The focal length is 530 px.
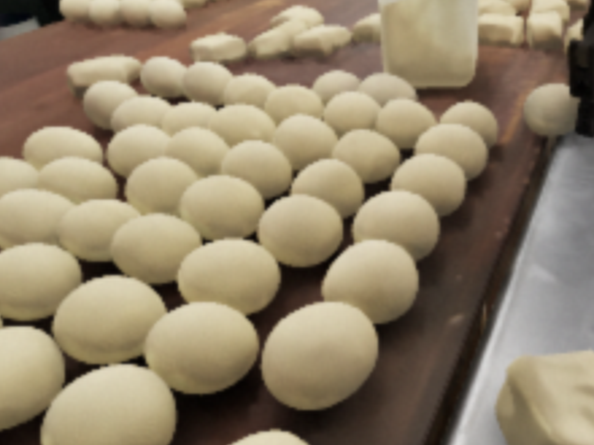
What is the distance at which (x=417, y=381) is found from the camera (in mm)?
285

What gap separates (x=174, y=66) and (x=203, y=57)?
100 millimetres

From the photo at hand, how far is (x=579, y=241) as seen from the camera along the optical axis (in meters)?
0.35

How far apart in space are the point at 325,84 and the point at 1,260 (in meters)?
0.36

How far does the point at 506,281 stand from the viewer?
333mm

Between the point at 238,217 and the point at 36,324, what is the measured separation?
144mm

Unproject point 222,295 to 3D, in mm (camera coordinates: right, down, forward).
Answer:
(-36, 46, 341)

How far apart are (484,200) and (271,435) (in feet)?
0.91

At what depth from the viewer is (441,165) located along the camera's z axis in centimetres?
39.8

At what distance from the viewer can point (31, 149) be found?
56.2 cm

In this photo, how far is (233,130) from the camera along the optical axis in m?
0.54

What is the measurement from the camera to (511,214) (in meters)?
0.40

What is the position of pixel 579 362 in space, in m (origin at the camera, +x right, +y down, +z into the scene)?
(0.131, 0.065, 0.214)

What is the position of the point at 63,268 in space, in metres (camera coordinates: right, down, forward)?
(-0.137, 0.034, 0.401)

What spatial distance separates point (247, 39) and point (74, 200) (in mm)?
519

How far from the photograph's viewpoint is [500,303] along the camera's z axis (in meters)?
0.32

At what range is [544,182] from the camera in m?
0.42
